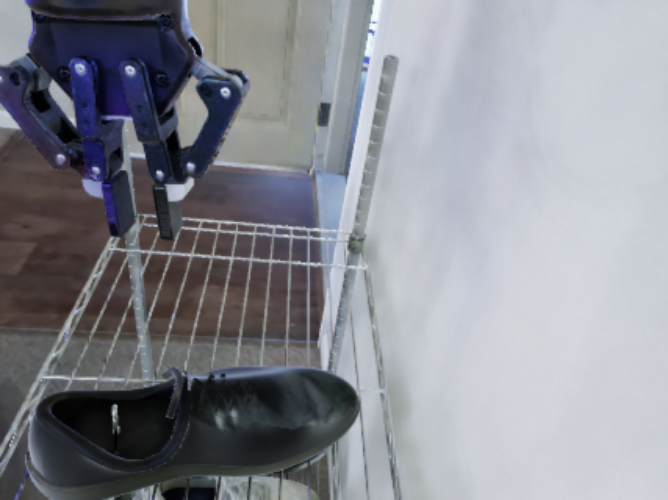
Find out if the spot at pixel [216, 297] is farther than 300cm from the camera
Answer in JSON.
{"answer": false}
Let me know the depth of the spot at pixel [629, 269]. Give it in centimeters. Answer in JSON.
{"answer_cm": 27.4}
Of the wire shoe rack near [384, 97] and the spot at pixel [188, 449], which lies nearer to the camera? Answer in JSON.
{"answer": "spot at pixel [188, 449]"}
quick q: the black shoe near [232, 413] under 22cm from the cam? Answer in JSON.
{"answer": false}
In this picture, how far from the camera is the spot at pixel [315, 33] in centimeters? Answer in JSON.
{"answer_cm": 181.4}
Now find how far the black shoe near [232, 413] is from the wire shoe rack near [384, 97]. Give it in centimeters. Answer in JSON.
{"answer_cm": 47.6}
